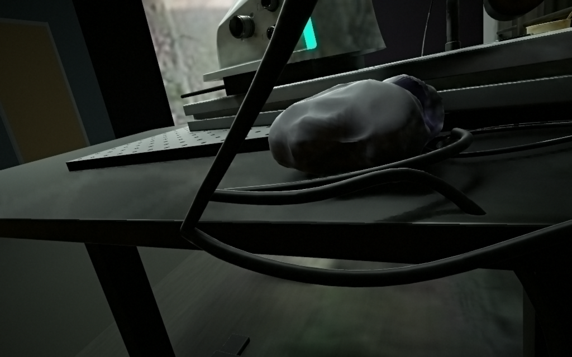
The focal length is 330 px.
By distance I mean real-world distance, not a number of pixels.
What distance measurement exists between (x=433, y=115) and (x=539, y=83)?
0.061 metres

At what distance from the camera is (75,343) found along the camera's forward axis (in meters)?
1.275

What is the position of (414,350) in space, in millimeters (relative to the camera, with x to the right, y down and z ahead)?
(378, 505, 980)

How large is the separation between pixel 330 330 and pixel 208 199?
3.757 ft

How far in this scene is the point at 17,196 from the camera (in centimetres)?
32.6

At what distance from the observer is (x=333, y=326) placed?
1127mm

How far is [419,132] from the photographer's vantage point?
0.145 metres

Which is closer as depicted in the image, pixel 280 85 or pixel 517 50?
pixel 517 50

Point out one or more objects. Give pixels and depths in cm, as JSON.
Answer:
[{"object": "crumpled bag", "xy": [374, 138], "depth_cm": 13.8}]

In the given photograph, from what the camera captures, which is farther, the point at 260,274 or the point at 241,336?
the point at 260,274

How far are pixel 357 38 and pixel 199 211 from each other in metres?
0.299

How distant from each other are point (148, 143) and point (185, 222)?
0.380 metres

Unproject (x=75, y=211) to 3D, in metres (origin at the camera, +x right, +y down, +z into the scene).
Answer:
(-0.141, 0.022, 0.223)

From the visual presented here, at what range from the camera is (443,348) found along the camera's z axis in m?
0.967

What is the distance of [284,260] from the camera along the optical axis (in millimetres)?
1598

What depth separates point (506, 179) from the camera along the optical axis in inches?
5.29

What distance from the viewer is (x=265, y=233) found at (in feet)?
0.468

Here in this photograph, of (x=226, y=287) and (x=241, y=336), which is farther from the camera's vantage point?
(x=226, y=287)
